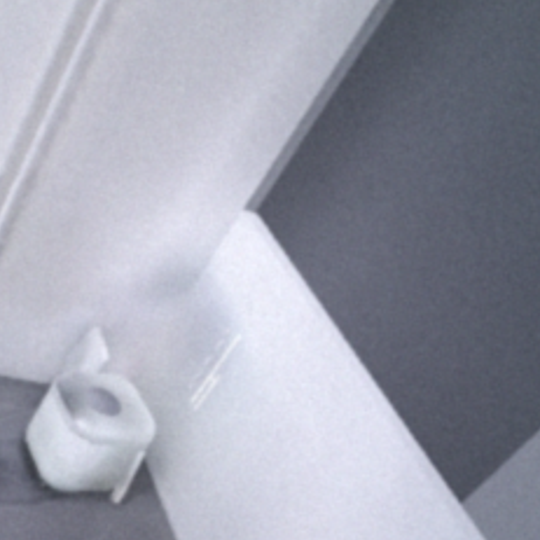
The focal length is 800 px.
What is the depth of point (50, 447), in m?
1.64
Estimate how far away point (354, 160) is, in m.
2.04
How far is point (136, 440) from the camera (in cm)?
163.9
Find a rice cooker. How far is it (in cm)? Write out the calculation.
Location: (85, 424)
Edge pixels: (47, 394), (146, 444)
Size in pixels = sqrt((146 - 47)**2 + (444 - 394)**2) = 111 px
Physical size ~ 23.2 cm
Distance = focal length * physical size / size in pixels = 800 * 23.2 / 111 = 167.2 cm
